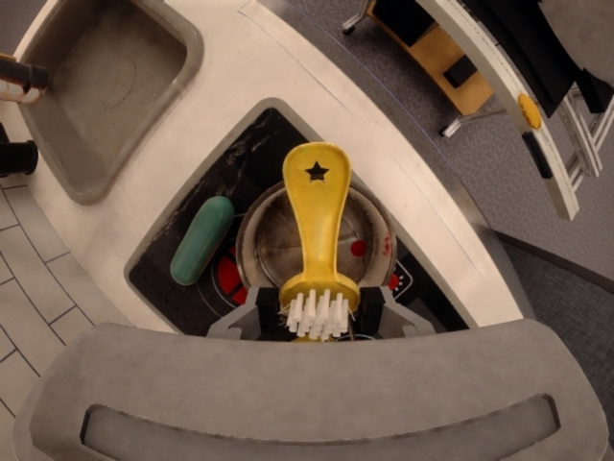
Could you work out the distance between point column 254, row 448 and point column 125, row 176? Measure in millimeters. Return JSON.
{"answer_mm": 210}
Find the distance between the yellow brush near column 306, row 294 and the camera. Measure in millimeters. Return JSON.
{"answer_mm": 132}
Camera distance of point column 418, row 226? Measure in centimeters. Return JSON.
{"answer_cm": 19.2}
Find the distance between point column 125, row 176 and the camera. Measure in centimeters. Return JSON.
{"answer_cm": 18.3}
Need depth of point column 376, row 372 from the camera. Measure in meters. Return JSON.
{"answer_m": 0.074}
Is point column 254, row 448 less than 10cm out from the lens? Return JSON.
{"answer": true}
